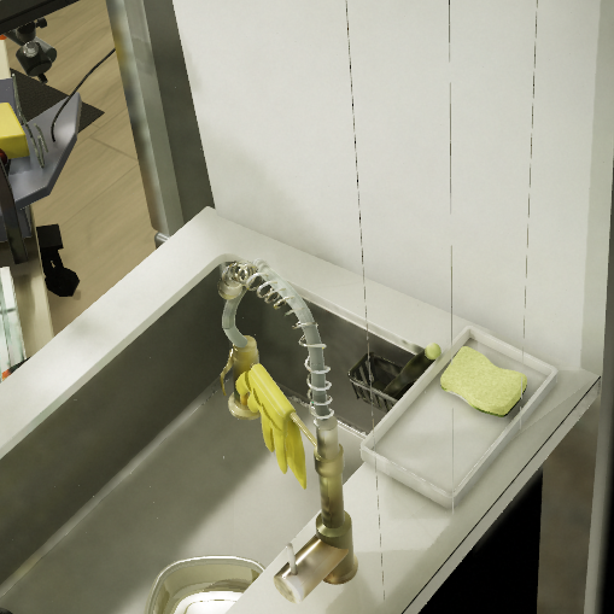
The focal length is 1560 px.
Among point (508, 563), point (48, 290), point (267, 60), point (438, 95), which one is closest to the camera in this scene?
point (438, 95)

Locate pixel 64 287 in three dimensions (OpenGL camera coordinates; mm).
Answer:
(-551, 44, -3546)

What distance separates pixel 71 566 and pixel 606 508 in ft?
2.799

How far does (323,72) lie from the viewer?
6.417ft

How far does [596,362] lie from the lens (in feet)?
6.627

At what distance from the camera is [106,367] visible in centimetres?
215.2

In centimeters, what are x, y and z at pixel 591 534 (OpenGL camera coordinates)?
(41.9, -33.6, -228.7)

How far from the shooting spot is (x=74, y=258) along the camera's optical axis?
3663mm

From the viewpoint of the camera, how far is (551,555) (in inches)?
93.57

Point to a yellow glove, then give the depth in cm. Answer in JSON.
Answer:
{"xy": [263, 386], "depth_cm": 178.5}

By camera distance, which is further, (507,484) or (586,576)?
(586,576)

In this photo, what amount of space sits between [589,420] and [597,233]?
1.156 ft

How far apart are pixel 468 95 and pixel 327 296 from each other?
1.479 feet

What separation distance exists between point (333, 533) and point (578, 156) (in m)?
0.517

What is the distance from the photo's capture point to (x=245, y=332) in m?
2.351

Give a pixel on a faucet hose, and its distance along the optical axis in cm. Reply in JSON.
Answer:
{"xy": [263, 268], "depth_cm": 165.4}

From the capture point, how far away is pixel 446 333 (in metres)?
2.110

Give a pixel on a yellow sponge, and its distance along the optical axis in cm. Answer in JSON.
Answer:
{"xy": [460, 376], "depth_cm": 201.0}

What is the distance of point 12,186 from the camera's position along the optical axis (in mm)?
2495

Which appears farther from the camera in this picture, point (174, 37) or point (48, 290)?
point (48, 290)
